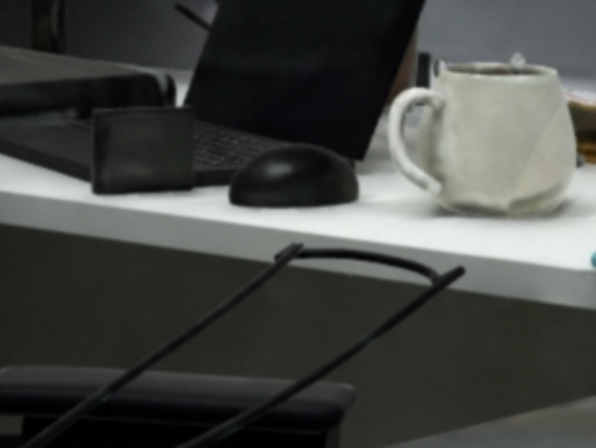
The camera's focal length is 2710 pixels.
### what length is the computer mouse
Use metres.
0.09 meters

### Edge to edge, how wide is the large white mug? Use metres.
0.14 meters

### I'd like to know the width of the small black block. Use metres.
0.08 meters

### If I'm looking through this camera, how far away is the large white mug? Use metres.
1.91 meters

